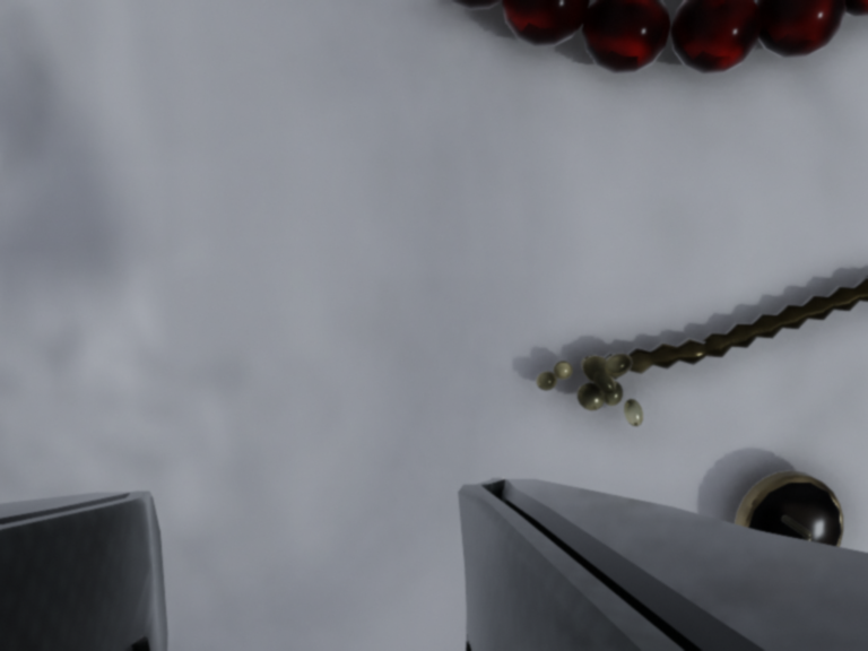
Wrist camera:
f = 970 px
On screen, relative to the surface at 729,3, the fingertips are lower.
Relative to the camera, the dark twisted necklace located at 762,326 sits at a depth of 127 mm.
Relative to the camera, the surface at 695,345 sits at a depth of 128 mm.
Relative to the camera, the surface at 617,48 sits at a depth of 116 mm.
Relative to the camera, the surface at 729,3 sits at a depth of 115 mm.
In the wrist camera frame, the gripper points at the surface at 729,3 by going up.
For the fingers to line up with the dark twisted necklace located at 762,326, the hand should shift 50 mm to the right.
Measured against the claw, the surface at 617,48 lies right.
